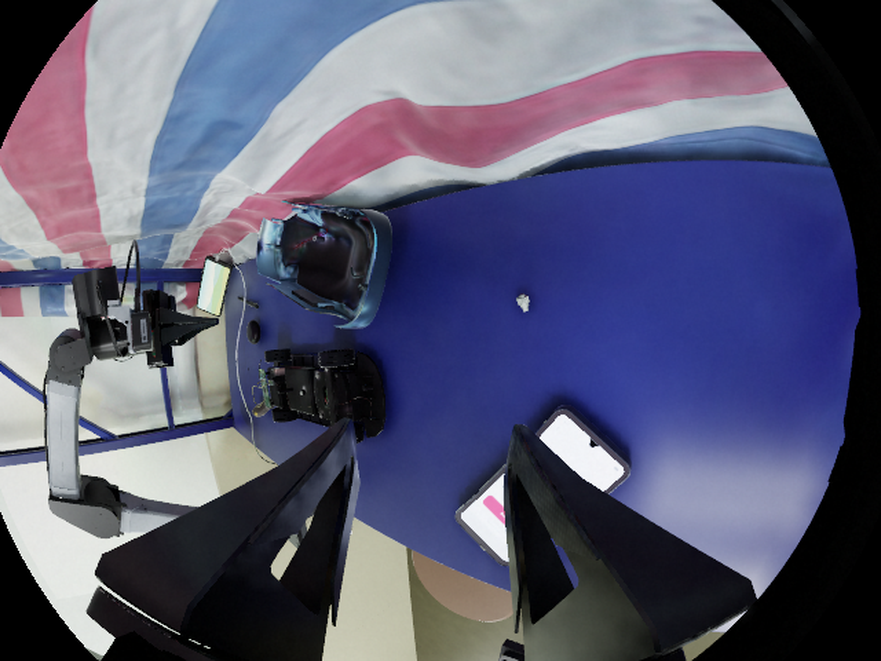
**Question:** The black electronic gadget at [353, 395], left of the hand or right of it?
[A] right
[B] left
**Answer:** B

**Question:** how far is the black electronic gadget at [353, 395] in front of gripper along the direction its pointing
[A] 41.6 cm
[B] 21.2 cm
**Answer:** B

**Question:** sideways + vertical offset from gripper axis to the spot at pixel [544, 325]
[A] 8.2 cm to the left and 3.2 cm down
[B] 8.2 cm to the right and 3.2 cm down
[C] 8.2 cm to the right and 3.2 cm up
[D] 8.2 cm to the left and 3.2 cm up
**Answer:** B

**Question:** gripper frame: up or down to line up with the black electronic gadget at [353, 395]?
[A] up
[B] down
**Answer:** B

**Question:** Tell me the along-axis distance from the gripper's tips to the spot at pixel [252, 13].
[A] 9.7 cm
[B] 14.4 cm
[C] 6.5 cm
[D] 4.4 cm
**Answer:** C

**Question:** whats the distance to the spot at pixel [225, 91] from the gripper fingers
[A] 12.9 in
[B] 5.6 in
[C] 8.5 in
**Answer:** C

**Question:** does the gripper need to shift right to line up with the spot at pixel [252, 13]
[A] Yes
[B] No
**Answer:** B

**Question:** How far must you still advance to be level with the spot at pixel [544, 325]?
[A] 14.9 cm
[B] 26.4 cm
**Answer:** A

